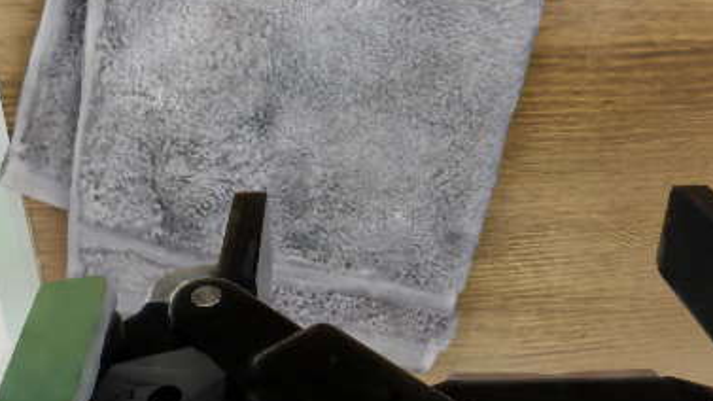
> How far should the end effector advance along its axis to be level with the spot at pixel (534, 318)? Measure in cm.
13.9 cm
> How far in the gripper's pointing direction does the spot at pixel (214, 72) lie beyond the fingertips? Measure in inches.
4.4 in
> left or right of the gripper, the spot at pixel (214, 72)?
left
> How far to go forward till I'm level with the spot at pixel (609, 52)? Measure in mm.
144 mm
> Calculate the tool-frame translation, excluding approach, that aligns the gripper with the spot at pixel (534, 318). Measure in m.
right by 0.073 m and down by 0.132 m
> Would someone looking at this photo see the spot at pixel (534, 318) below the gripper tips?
yes
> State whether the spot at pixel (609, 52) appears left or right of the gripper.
right
